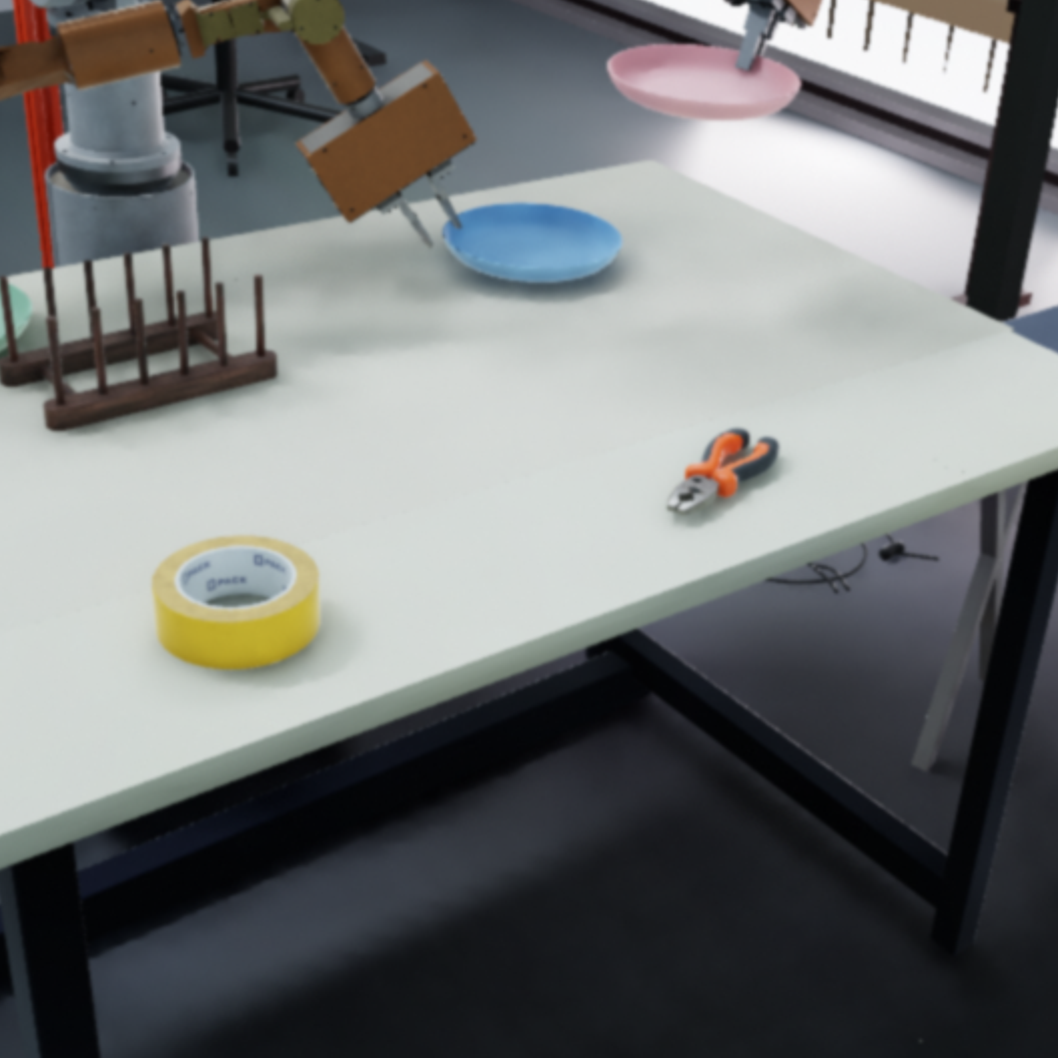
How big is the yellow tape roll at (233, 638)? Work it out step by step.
Real size ≈ 11.2 cm
Edges: (152, 602), (320, 602)
Size in the image = 320 - 152 = 168 px
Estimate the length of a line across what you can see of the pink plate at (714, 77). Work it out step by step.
Real size ≈ 18.9 cm
Edges: (609, 73), (797, 92)
Size in the image = √((797 - 609)² + (92 - 73)²) = 189 px
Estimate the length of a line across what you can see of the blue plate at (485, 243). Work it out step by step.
Real size ≈ 18.8 cm
Edges: (446, 242), (621, 242)
Size in the image = 621 - 446 = 175 px
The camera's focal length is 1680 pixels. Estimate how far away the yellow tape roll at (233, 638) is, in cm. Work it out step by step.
Depth = focal length × real size / size in the image = 1680 × 11.2 / 168 = 112.0 cm
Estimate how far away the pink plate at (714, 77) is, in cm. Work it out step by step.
Depth = focal length × real size / size in the image = 1680 × 18.9 / 189 = 168.0 cm
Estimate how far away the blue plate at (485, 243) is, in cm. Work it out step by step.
Depth = focal length × real size / size in the image = 1680 × 18.8 / 175 = 180.5 cm
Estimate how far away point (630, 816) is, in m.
2.19
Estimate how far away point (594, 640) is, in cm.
124.5
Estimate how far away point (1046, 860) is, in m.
2.18
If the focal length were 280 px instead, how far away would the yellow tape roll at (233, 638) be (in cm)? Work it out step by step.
Depth = focal length × real size / size in the image = 280 × 11.2 / 168 = 18.7 cm
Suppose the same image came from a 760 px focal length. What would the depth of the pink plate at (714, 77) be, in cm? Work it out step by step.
Depth = focal length × real size / size in the image = 760 × 18.9 / 189 = 76.0 cm
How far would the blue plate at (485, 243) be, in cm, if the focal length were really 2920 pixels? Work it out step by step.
Depth = focal length × real size / size in the image = 2920 × 18.8 / 175 = 313.7 cm
